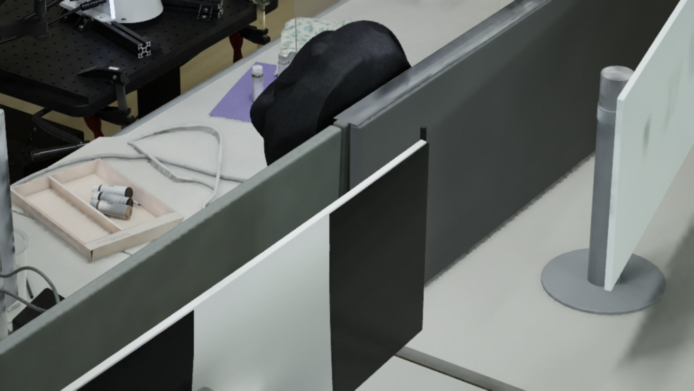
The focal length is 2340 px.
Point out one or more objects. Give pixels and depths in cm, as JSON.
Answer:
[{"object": "small bottle", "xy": [110, 190], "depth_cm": 434.3}, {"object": "grey cable", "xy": [74, 160], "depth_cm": 448.8}]

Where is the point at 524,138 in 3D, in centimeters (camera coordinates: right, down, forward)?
(32.4, -10.5, 427.4)

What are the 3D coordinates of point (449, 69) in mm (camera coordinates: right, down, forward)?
(174, -213, 3961)

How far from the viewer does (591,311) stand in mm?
4021

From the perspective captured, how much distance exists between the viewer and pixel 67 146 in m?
4.599

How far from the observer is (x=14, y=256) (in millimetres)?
3832

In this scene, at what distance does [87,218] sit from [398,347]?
1002 millimetres

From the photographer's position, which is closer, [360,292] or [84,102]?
[360,292]

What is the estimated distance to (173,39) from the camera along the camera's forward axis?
486.4 centimetres

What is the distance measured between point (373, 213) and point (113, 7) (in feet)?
5.578

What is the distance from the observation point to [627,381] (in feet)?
12.599

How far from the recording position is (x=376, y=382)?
383.4cm

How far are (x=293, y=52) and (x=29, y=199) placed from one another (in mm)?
743

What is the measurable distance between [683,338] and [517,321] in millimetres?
283

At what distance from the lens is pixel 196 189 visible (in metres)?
4.406

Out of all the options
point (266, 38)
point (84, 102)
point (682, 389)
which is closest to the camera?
point (682, 389)

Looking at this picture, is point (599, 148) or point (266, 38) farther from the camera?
point (266, 38)

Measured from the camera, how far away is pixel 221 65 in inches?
257.10
